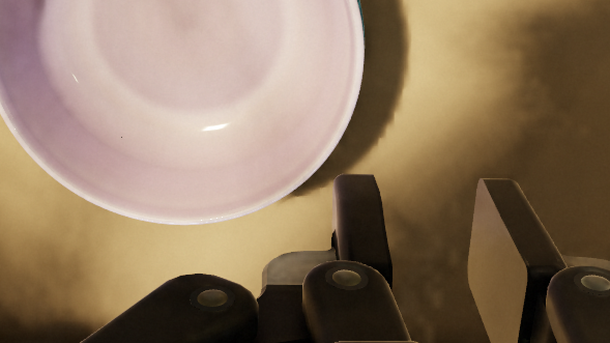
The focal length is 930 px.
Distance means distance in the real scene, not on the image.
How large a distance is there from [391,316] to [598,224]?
0.25 metres

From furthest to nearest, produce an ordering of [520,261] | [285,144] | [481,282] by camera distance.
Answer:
[285,144]
[481,282]
[520,261]

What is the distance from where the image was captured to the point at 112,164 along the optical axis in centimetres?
31.3

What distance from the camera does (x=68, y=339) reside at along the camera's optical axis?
1.271ft

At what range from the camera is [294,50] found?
1.025ft

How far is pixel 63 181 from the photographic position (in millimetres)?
298

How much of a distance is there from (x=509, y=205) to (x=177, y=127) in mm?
187

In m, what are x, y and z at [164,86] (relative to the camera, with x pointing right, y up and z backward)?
(-0.049, 0.029, -0.321)

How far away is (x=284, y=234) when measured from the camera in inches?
14.18

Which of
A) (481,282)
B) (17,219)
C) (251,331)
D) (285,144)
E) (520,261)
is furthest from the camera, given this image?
(17,219)

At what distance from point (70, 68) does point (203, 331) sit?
218 mm

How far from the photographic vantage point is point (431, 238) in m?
0.36

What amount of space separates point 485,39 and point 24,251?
0.647ft

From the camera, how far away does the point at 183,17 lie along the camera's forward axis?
0.31 m

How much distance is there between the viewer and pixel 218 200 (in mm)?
306

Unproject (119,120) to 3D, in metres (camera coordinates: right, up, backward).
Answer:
(-0.065, 0.018, -0.323)

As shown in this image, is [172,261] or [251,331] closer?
[251,331]

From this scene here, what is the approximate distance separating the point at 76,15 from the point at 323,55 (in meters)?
0.08

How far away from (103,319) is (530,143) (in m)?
0.18

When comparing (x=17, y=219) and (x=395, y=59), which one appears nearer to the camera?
(x=395, y=59)

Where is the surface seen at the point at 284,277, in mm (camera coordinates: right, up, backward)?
(-3, -16, -139)

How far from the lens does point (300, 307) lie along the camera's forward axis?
0.13 meters

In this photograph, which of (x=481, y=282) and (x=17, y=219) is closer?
(x=481, y=282)
